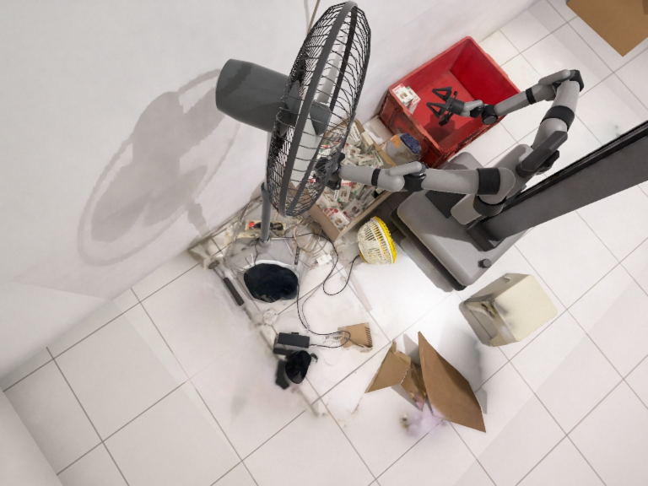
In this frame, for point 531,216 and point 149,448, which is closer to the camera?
point 531,216

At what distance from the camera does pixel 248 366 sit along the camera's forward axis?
5.349 feet

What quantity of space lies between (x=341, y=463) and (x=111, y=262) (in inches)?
48.48

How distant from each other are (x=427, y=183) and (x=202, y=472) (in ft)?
4.74

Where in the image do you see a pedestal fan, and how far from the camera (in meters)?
(245,84), 0.669 meters

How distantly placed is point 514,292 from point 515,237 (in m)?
0.25

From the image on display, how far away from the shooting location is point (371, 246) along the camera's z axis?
1635mm

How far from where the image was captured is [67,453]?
149.5 centimetres

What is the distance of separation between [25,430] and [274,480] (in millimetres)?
1020

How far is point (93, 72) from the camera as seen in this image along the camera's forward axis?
0.69m

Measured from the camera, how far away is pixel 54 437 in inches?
59.17

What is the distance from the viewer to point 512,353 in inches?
68.93

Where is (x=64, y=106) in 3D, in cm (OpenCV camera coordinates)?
(-49.1, -25.8, 70.4)

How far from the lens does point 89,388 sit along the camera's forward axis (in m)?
1.55

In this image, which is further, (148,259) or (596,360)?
(596,360)

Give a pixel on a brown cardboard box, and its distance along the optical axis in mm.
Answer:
[335, 232], 1633 mm

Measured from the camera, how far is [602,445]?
1697 millimetres

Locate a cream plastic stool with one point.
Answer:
(517,315)

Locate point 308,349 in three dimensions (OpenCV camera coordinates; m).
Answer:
(-0.070, 0.480, 1.669)

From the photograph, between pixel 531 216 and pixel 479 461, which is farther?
pixel 479 461
